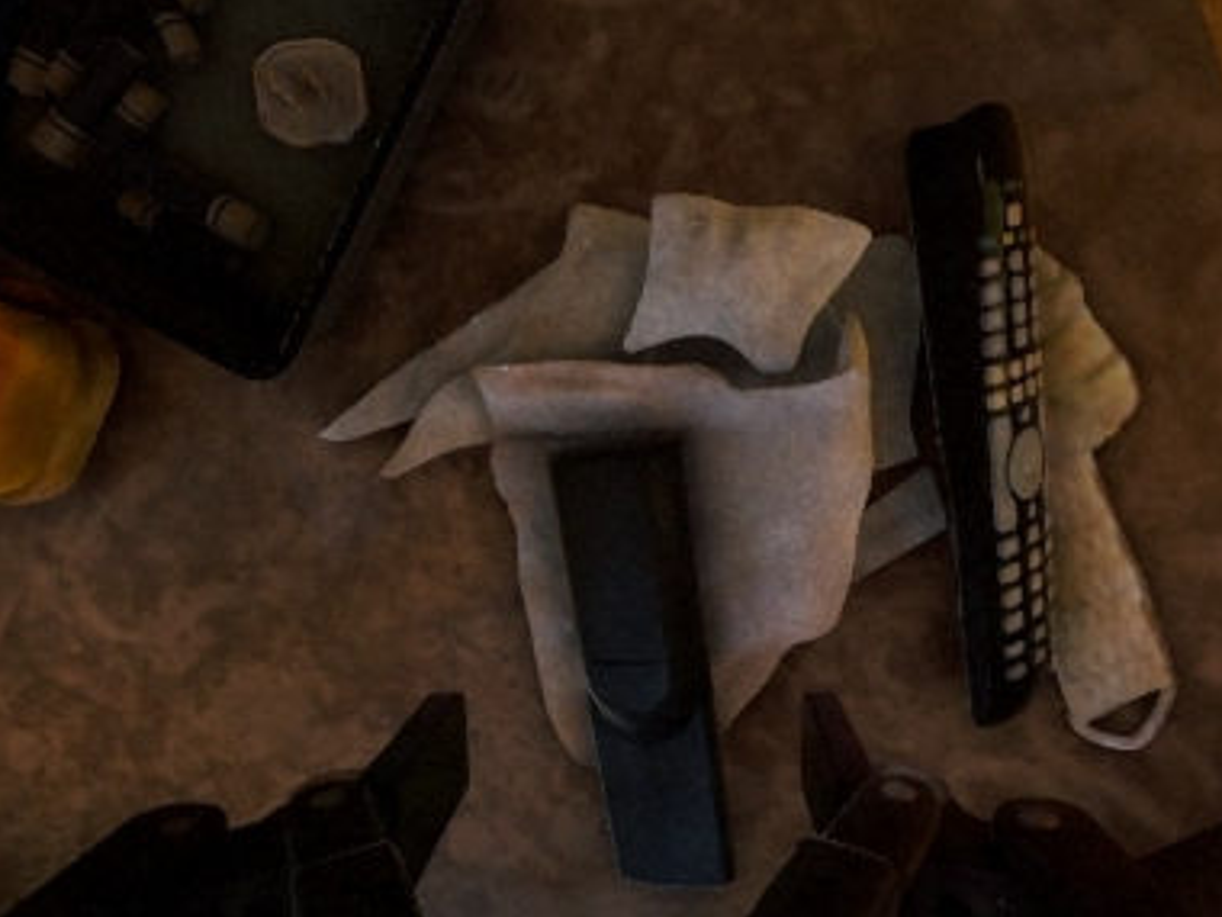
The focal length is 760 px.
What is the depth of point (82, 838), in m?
0.336
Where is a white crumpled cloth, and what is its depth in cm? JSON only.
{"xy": [747, 304], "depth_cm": 22.3}
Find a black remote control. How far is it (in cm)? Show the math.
Location: (689, 847)
Endpoints: (582, 673), (710, 652)
Apparent size = sqrt((710 - 582)^2 + (673 - 652)^2) = 130 px
Actual size: about 4.8 cm
Distance = focal length * actual size / apparent size = 760 * 4.8 / 130 = 28.1 cm
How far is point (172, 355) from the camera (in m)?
0.301
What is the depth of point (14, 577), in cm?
31.6
